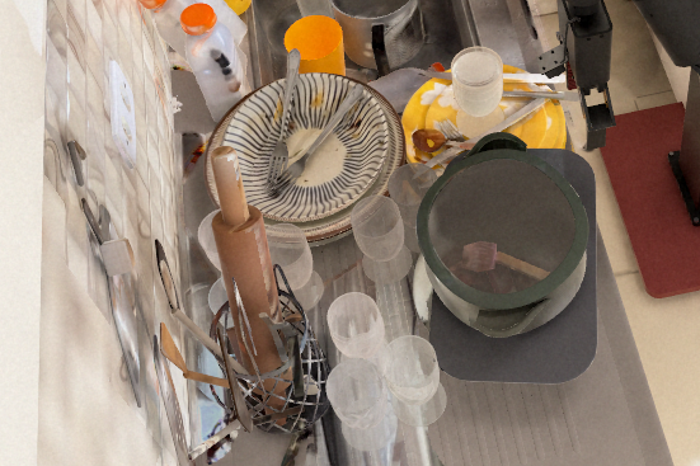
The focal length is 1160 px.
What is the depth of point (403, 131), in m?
1.592
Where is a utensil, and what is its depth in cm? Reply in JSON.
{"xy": [175, 420], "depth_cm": 120.6}
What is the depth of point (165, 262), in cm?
126.6
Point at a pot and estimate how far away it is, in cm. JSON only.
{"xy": [483, 245], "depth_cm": 134.5}
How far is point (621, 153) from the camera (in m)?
2.630
